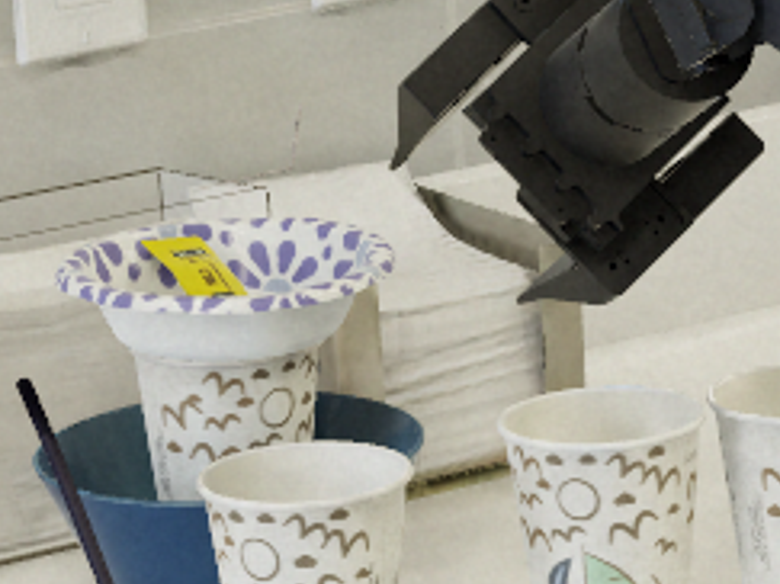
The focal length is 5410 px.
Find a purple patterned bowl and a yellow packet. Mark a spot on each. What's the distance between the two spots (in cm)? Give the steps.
Purple patterned bowl: pixel (149, 303), depth ≈ 234.6 cm
Yellow packet: pixel (197, 261), depth ≈ 243.5 cm
Difference in the image plane ≈ 2.0 cm
Depth difference = 243.5 - 234.6 = 8.9 cm
Distance = √(difference in the image plane² + depth difference²) = √(2.0² + 8.9²) = 9.1 cm
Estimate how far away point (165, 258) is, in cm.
244.1
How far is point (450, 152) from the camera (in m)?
2.760
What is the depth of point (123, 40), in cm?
263.2
